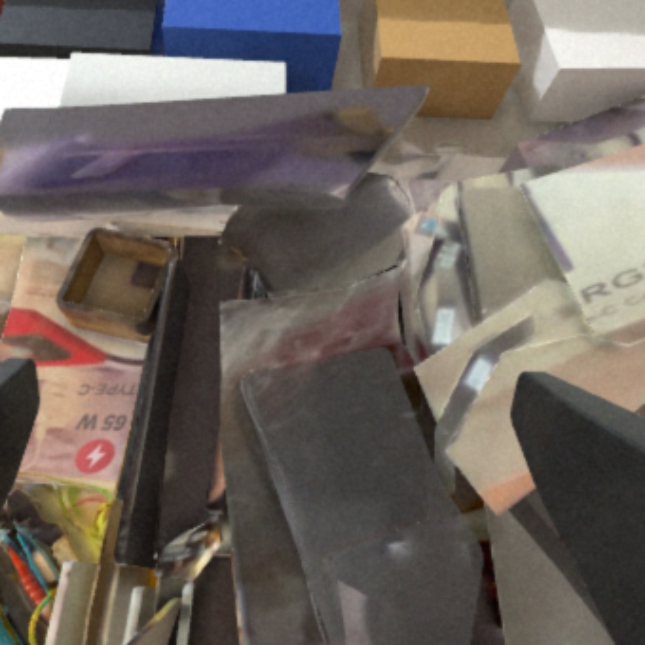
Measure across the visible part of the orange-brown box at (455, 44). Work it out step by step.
Actual span ≈ 12.5 cm
Endpoints: (358, 40), (515, 47)
Span in pixels = √((515 - 358)² + (47 - 40)²) = 157 px
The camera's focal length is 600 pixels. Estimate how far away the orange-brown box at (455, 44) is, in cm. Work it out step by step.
Depth = focal length × actual span / span in pixels = 600 × 12.5 / 157 = 47.8 cm
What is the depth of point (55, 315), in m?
0.352
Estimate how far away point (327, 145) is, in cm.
33.4
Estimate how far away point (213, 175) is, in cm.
32.0
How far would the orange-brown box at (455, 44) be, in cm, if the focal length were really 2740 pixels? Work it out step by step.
Depth = focal length × actual span / span in pixels = 2740 × 12.5 / 157 = 218.2 cm
